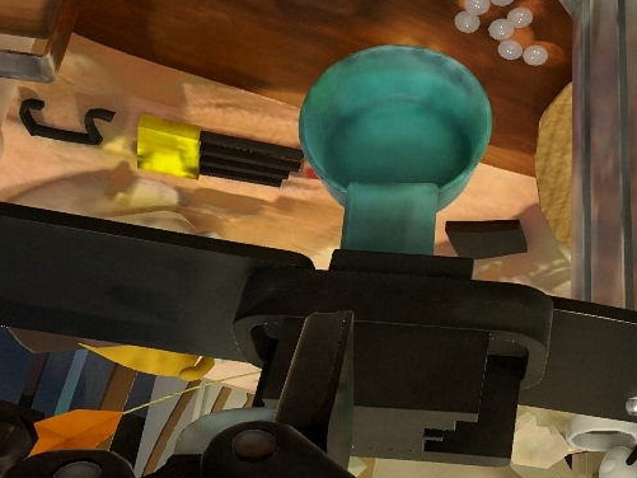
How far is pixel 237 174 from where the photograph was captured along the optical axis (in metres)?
0.738

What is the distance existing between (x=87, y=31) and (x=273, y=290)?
1.275ft

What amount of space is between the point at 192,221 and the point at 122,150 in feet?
0.324

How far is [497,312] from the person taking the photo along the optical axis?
0.291 m

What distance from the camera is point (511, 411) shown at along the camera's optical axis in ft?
1.020

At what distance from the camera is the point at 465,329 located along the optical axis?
11.39 inches

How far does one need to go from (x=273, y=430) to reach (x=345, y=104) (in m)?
0.276

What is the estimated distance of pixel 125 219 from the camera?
80.1cm

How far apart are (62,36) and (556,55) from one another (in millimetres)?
320

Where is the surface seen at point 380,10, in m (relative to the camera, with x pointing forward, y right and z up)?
(0.582, 0.037, 0.134)

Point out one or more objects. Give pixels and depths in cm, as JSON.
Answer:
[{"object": "black bent rod", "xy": [29, 122], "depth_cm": 72.4}]

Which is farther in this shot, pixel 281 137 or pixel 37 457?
pixel 281 137

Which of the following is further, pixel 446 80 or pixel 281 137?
pixel 281 137

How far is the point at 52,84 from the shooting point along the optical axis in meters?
0.688

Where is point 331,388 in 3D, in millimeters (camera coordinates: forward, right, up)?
(131, 2, -19)

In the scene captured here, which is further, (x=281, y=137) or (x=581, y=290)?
(x=281, y=137)

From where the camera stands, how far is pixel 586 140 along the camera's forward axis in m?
0.422

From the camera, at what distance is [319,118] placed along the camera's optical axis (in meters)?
0.372
